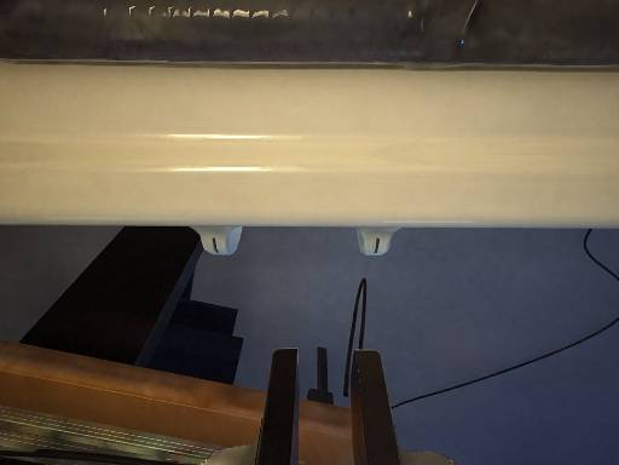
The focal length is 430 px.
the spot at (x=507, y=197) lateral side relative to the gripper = right
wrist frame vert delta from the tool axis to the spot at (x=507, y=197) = 3.7 cm up
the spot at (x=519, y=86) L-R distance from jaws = 5.4 cm to the right
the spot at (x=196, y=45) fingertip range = 9.1 cm
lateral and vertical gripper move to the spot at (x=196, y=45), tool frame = 3.2 cm to the left; 7.8 cm up
